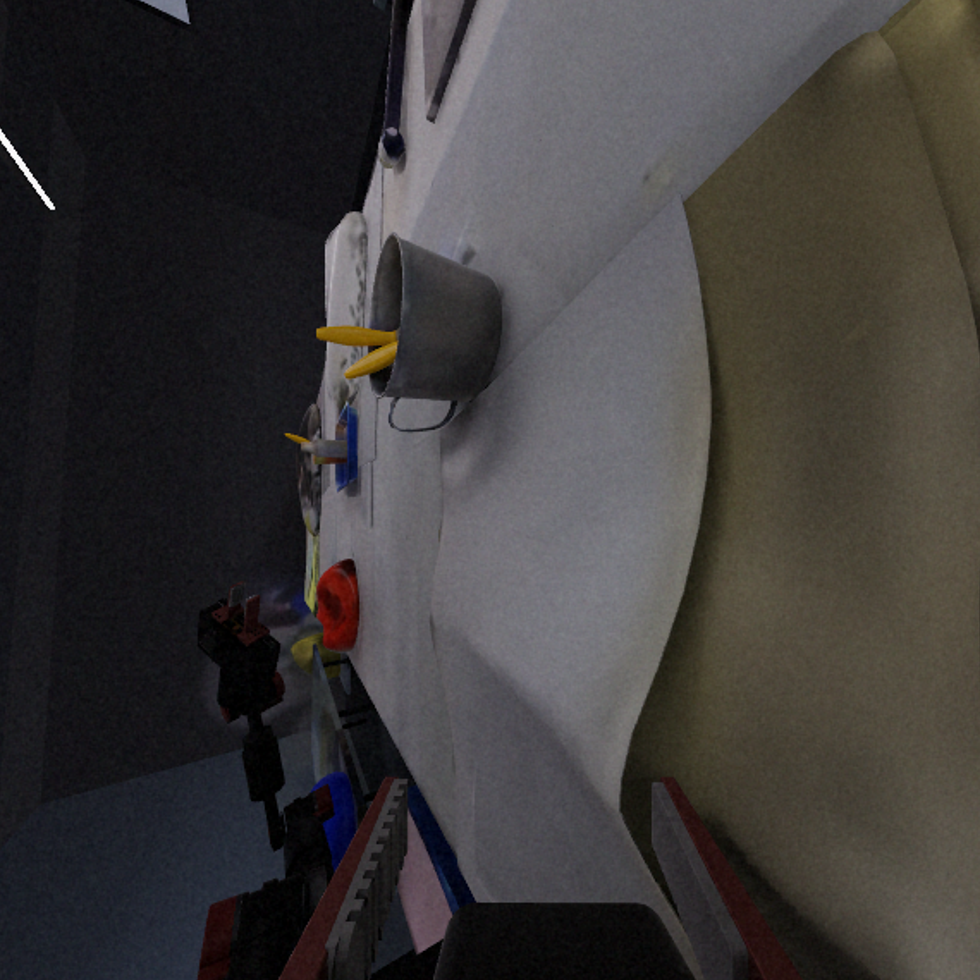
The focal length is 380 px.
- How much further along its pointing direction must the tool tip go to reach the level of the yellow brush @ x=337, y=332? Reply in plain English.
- For the fingertips to be even with the yellow brush @ x=337, y=332, the arm must advance 275 mm.
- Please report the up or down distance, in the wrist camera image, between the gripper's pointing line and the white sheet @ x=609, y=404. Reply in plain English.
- In the wrist view, the vertical jog that puts the tool tip in line with the white sheet @ x=609, y=404 is 141 mm up.
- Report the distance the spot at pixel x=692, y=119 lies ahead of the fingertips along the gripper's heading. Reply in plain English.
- Counting only the direction the gripper points, the spot at pixel x=692, y=119 is ahead of the jaw tips by 77 mm.
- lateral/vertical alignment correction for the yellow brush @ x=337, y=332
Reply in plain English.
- To line the gripper up with the yellow brush @ x=337, y=332, it should move 181 mm left and 249 mm up.
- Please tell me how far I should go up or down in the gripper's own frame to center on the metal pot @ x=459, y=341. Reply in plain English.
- On the wrist cam picture, the metal pot @ x=459, y=341 is away from where the fingers aim, vertically, by 217 mm up.
